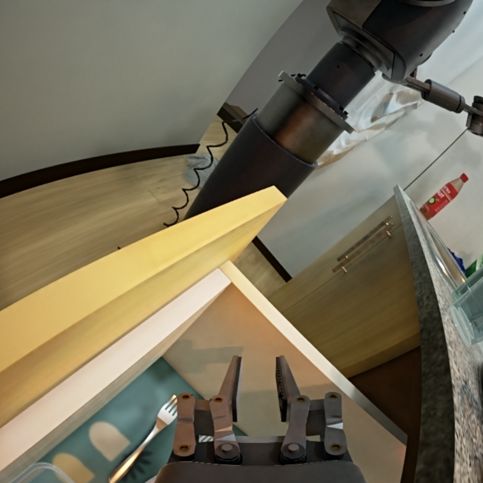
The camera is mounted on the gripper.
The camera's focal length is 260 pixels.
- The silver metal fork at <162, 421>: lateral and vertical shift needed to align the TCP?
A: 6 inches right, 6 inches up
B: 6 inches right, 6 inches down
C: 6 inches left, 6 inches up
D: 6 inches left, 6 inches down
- D
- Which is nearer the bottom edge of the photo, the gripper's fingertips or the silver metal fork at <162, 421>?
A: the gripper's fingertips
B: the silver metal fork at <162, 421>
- B
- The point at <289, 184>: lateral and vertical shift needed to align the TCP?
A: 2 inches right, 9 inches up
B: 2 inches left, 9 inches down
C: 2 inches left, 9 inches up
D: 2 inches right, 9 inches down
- A
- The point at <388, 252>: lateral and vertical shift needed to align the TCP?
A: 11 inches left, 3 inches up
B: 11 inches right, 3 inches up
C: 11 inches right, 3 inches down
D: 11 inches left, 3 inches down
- B
